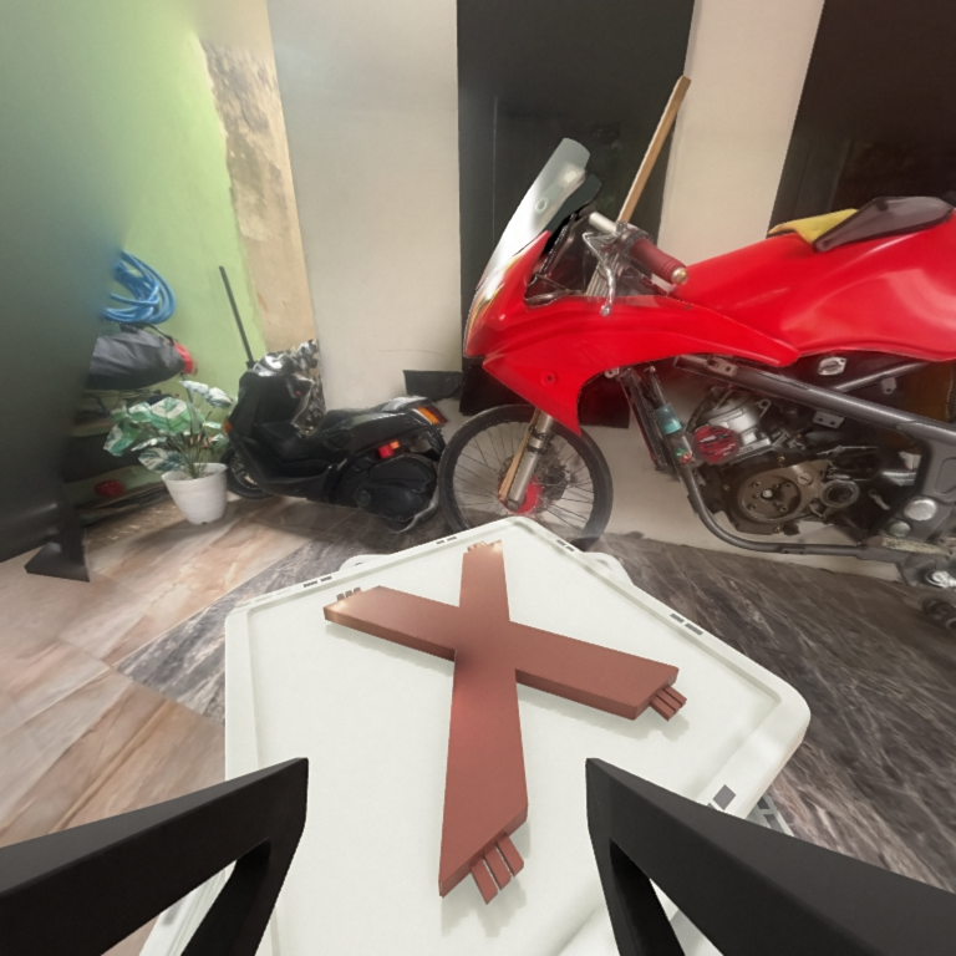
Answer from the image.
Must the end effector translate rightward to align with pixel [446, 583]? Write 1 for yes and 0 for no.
0
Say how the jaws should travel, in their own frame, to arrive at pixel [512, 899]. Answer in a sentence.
You'd move 0.020 metres right, 0.080 metres down and 0.065 metres forward.
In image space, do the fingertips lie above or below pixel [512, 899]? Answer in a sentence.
In the picture, the fingertips are above pixel [512, 899].
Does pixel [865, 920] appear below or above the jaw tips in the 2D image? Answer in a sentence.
Pixel [865, 920] appears below the jaw tips in the 2D image.
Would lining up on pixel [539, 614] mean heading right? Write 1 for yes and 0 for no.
1
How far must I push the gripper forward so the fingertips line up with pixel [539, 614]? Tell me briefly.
Around 0.193 metres forward.
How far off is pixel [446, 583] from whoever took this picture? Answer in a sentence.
Its depth is about 0.304 metres.
